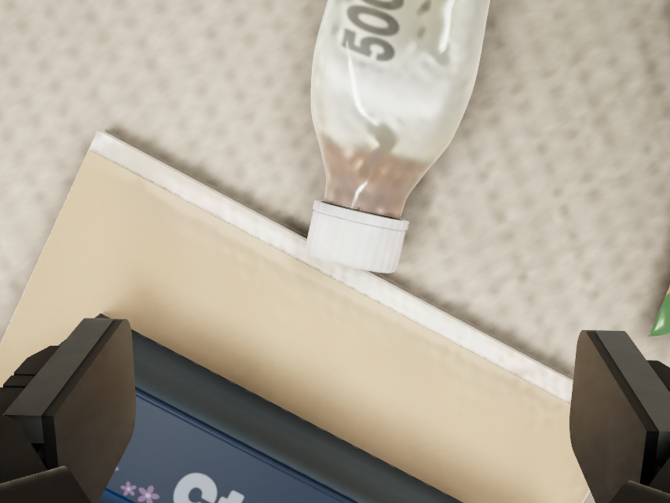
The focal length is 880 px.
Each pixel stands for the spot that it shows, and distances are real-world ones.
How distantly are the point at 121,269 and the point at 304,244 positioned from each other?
63mm

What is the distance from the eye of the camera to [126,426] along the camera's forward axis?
14.9 cm

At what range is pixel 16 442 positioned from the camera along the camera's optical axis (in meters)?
0.106

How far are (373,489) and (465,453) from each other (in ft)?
0.142

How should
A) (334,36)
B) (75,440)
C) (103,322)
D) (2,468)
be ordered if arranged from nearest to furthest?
(2,468) < (75,440) < (103,322) < (334,36)

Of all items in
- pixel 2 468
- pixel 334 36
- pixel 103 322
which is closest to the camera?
pixel 2 468

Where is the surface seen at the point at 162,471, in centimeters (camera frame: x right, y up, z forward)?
(-5.1, -6.5, 26.5)

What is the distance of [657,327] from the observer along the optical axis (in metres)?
0.302

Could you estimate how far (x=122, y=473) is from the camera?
26.6cm

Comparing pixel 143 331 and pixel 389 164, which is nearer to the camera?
pixel 389 164

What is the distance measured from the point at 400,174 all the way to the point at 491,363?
77 millimetres

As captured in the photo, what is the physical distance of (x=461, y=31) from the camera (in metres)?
0.259

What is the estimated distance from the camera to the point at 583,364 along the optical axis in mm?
144

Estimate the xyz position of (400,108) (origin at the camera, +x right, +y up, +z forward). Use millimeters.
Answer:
(20, 42, 261)

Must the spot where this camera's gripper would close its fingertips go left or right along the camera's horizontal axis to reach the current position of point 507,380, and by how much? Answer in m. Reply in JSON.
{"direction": "right", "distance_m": 0.056}

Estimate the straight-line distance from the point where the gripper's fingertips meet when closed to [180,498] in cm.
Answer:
13.4

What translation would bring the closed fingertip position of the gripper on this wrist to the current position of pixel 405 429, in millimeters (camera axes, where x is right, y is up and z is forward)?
(21, -41, 151)

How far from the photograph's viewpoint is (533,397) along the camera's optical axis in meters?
0.304

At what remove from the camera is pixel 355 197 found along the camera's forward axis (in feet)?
0.898

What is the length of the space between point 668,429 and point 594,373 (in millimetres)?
25

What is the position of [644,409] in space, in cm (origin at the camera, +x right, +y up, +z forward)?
(4.1, -2.1, 11.7)

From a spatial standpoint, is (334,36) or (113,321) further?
(334,36)

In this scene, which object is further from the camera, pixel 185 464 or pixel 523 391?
pixel 523 391

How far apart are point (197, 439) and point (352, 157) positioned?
9.6cm

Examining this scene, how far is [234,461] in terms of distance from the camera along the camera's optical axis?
26.3 centimetres

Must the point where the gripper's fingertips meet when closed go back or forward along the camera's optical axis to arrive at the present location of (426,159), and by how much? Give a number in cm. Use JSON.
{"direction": "forward", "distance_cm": 12.0}
